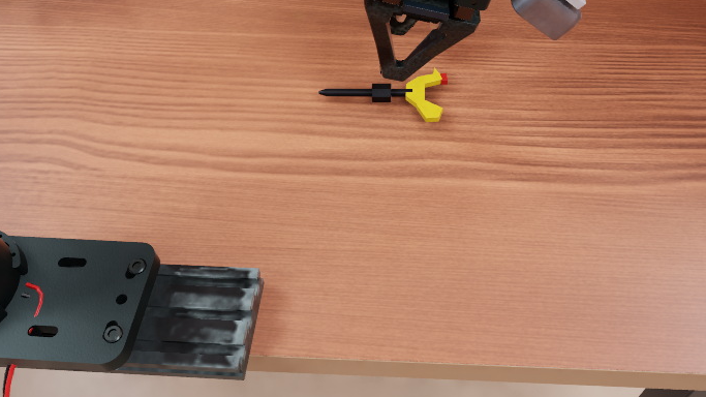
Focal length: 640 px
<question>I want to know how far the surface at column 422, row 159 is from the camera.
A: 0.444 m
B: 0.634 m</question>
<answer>A</answer>
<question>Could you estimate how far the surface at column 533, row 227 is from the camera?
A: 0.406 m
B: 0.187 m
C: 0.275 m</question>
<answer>A</answer>
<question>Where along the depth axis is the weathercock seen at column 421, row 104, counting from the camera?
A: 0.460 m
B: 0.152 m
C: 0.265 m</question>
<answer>A</answer>
